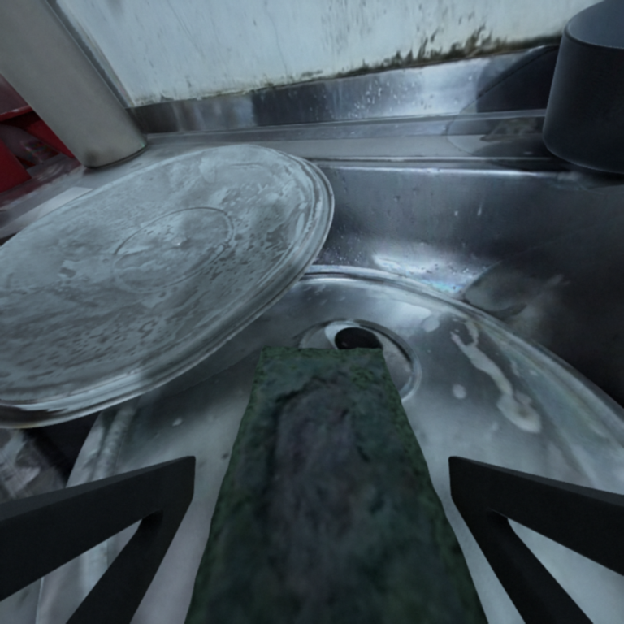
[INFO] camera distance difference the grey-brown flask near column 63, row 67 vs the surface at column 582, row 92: 0.145 m
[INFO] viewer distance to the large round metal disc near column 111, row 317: 0.150 m
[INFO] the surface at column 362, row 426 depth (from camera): 0.080 m
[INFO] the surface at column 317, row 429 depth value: 0.078 m
